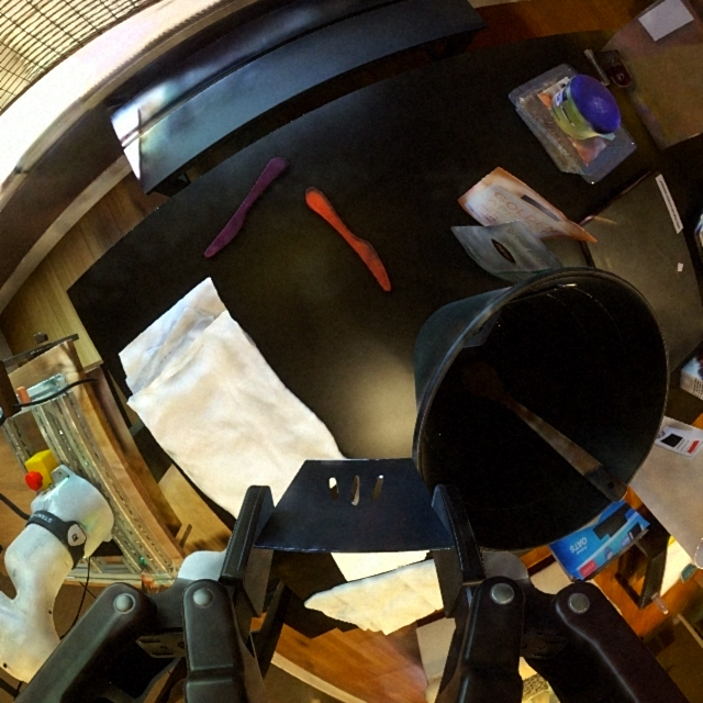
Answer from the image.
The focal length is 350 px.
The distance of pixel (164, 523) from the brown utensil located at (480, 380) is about 674 mm.
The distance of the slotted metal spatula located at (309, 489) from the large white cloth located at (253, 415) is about 407 mm.
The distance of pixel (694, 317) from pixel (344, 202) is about 762 mm.
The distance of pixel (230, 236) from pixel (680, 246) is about 827 mm.
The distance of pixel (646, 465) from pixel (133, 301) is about 905 mm.
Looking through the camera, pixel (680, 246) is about 466 mm away.
